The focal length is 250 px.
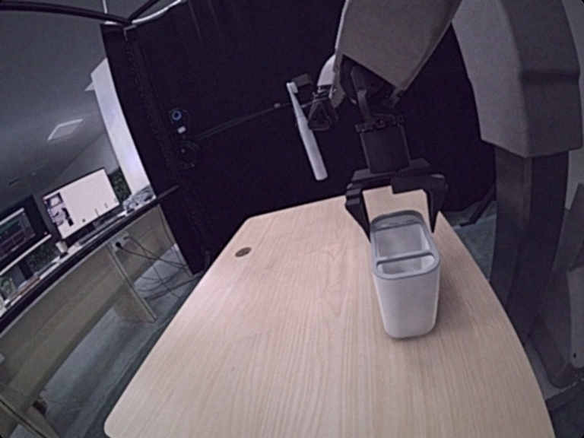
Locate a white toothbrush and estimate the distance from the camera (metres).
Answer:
(302, 119), 0.506 metres

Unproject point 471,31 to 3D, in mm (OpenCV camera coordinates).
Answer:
(302, -316, 260)

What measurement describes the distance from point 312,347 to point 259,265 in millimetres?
292

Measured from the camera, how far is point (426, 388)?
20.2 cm

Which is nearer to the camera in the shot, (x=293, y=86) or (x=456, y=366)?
(x=456, y=366)

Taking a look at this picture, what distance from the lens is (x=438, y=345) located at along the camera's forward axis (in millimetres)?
246

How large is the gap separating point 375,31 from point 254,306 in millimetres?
455

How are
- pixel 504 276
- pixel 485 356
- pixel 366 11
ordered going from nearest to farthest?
pixel 366 11 < pixel 485 356 < pixel 504 276

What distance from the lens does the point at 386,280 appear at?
0.241 meters

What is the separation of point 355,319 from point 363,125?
0.883 ft

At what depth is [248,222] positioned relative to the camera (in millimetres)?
882

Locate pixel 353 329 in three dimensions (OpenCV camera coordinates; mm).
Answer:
(87, 157, 325)

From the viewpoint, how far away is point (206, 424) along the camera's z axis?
23.4 cm

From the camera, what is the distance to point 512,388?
0.145 meters

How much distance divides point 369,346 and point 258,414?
0.167 m

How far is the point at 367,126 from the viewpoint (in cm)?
27.0

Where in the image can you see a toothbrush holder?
(415, 302)

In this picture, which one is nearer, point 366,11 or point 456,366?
point 366,11

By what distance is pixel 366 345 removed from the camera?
0.292 m
